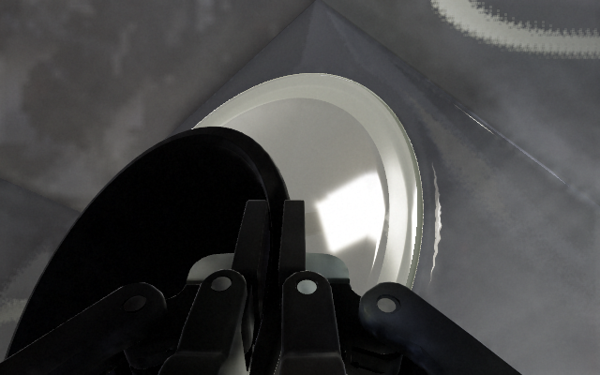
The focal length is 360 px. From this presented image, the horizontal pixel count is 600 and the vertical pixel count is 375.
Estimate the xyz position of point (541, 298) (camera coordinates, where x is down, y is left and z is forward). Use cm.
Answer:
(4.2, -9.2, 13.7)

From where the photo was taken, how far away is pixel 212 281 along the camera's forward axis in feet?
0.28

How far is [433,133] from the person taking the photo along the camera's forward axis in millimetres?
198

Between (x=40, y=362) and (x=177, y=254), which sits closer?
(x=40, y=362)

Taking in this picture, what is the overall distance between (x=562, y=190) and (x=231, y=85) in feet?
0.96

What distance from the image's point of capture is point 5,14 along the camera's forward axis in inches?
10.71

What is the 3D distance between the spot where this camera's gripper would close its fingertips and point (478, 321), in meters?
0.09

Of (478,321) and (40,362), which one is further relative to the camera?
(478,321)

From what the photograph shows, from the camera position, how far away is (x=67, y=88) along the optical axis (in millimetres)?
320

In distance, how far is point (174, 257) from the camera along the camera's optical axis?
230 mm

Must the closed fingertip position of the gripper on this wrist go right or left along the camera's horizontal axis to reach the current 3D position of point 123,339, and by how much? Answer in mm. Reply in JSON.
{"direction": "left", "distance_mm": 28}

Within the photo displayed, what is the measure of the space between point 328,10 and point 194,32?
0.12 m

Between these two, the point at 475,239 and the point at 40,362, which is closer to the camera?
the point at 40,362

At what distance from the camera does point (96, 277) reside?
0.22 meters

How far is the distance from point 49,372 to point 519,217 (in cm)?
16.8

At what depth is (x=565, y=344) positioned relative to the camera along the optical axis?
12.6cm

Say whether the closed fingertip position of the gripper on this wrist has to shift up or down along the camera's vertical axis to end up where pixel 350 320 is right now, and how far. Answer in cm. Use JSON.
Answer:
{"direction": "down", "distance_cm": 1.8}

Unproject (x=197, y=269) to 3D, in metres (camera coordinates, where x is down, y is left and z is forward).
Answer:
(0.022, 0.028, 0.097)

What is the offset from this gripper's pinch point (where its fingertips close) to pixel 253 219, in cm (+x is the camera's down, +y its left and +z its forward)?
(-0.3, 0.6, -1.7)

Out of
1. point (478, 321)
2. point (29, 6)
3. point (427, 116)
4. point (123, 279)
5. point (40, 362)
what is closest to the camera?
point (40, 362)

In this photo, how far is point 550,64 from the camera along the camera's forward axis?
11.1 cm

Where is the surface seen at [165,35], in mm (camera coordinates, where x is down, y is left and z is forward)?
(-136, 120, 319)

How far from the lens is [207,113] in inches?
14.18

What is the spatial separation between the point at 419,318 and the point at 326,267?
2.9cm

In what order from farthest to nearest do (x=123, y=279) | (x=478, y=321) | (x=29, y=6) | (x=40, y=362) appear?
(x=29, y=6), (x=123, y=279), (x=478, y=321), (x=40, y=362)

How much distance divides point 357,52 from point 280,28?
0.378 ft

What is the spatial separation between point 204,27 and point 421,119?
0.733 ft
